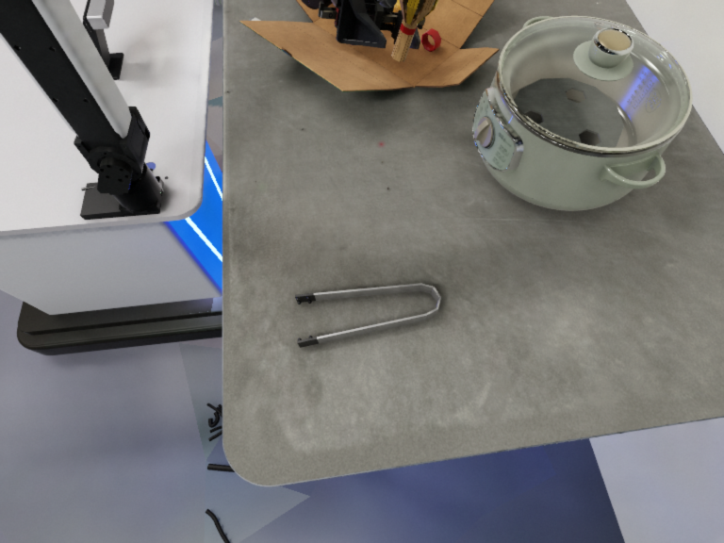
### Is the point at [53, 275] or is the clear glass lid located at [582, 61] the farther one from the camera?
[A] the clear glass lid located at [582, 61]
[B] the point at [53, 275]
[B] the point at [53, 275]

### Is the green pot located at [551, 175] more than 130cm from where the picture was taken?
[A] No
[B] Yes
[A] No

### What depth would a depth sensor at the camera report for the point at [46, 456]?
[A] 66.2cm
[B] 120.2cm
[B] 120.2cm

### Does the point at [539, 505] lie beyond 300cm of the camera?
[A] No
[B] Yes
[A] No

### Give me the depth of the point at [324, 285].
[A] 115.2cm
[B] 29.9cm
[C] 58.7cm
[C] 58.7cm

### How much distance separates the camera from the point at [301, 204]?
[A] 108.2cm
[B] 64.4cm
[B] 64.4cm

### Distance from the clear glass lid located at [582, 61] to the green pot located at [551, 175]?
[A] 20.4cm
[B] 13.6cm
[B] 13.6cm

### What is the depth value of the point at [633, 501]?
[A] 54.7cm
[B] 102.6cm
[B] 102.6cm

